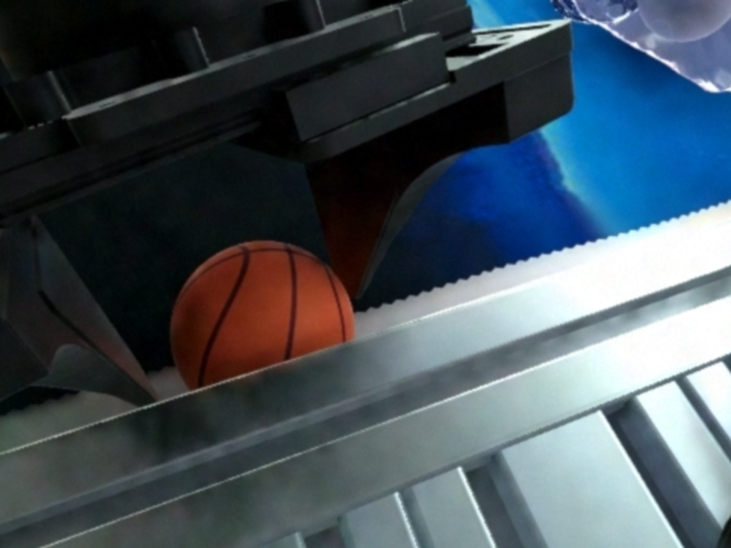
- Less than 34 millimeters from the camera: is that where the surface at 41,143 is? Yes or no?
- No.
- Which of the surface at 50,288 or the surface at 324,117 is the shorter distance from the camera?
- The surface at 324,117.
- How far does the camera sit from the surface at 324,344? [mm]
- 172 millimeters.
